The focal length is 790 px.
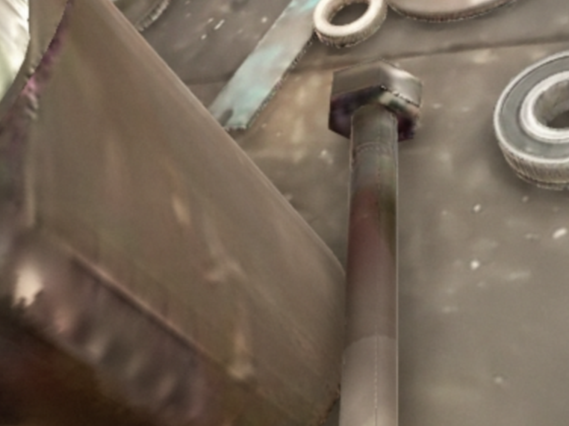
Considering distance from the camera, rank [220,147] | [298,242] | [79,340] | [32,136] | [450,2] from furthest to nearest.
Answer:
[450,2] > [298,242] > [220,147] > [79,340] > [32,136]

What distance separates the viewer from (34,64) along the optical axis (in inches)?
5.04

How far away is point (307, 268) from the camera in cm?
20.2

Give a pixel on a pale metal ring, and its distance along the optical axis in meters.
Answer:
[379,2], 0.289 meters

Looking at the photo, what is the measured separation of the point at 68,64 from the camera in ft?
0.45

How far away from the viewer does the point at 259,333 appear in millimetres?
182

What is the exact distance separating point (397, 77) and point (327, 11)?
0.08 meters

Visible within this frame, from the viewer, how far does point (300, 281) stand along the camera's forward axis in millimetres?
197

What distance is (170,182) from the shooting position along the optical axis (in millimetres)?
157

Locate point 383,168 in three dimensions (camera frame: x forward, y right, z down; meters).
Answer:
(0.225, 0.028, -0.013)

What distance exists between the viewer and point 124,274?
0.15 metres

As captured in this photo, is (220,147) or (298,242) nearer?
(220,147)

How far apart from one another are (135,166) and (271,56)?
17.0 cm

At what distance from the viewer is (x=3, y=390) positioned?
0.15 m

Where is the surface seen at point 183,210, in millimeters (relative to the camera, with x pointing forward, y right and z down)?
(160, -20, 0)

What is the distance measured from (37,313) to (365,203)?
0.10 metres

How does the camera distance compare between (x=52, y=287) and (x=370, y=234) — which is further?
(x=370, y=234)
